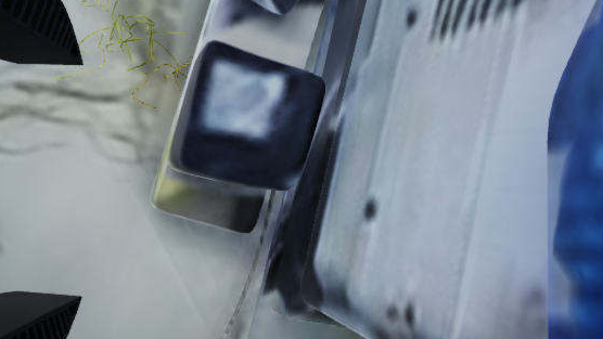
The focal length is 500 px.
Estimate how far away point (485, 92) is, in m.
0.180
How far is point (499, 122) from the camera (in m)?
0.170
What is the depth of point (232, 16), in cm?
26.8
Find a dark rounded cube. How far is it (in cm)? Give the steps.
Location: (244, 99)
Edge pixels: (183, 101), (312, 139)
Apparent size = sqrt((312 - 183)**2 + (139 - 101)**2) = 134 px
True size ~ 6.3 cm
Distance = focal length * true size / apparent size = 500 * 6.3 / 134 = 23.5 cm
